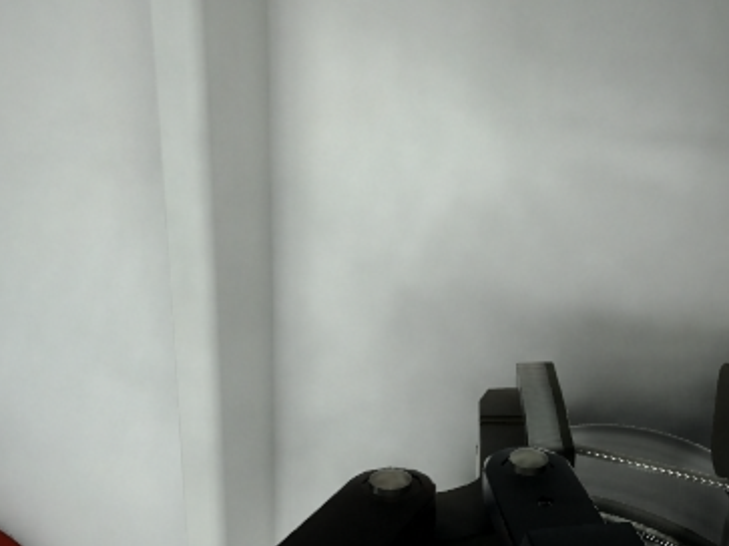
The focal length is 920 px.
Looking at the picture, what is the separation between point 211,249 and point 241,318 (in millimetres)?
22

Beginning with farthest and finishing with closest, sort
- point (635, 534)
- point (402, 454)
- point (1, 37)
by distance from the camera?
point (1, 37)
point (402, 454)
point (635, 534)

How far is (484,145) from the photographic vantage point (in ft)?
0.620

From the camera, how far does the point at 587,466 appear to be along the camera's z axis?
0.583ft

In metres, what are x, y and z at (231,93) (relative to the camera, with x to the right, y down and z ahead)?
(-0.028, -0.038, 0.198)

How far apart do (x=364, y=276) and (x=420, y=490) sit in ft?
0.342

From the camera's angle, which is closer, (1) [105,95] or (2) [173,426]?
(1) [105,95]

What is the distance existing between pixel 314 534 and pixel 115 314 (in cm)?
18.0

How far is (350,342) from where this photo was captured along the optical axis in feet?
0.738

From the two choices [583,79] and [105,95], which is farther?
[105,95]

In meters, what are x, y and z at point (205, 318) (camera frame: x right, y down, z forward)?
(-0.036, 0.010, 0.214)

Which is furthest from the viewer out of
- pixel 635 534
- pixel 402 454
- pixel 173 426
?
pixel 173 426

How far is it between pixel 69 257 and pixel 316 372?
88 millimetres

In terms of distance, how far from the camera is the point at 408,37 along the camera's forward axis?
0.188m

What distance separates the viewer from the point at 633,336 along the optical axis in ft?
0.620

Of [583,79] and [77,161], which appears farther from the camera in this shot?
[77,161]

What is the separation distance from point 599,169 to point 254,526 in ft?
0.452

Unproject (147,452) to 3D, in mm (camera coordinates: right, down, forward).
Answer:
(-67, 56, 290)

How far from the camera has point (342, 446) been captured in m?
0.239

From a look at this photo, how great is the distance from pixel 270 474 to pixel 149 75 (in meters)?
0.109

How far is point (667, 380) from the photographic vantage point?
18.9 cm

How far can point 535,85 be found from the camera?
0.179 metres

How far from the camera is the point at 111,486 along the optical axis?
12.05 inches
